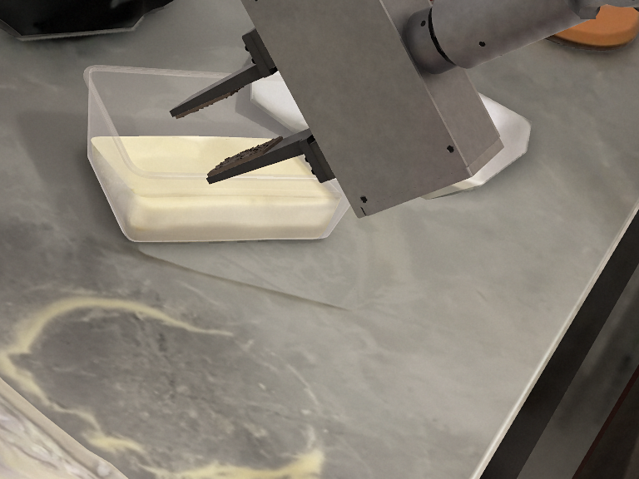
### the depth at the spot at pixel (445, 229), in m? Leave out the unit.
1.63

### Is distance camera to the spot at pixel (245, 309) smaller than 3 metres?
yes

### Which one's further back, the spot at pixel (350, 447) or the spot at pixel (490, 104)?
spot at pixel (490, 104)

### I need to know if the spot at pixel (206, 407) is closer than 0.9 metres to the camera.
no

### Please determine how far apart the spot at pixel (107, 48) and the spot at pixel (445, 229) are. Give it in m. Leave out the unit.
0.27

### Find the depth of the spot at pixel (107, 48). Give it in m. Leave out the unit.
1.66

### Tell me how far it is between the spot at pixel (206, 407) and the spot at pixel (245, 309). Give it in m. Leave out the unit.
0.11

